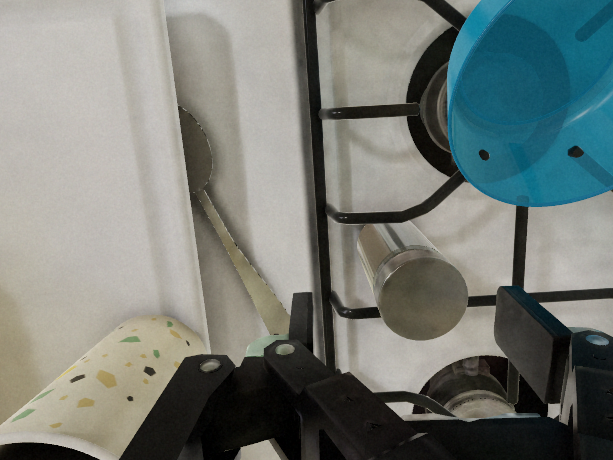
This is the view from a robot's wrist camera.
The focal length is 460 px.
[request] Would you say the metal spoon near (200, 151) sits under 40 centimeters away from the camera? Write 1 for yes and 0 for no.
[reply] 1
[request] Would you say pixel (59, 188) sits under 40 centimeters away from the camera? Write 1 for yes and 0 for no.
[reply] 1
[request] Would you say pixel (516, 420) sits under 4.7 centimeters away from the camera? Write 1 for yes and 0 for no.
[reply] 0
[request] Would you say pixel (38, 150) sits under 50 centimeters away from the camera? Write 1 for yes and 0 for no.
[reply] 1
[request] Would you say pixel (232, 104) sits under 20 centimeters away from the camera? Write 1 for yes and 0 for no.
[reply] 0
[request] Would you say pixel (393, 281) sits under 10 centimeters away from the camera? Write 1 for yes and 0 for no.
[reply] 0
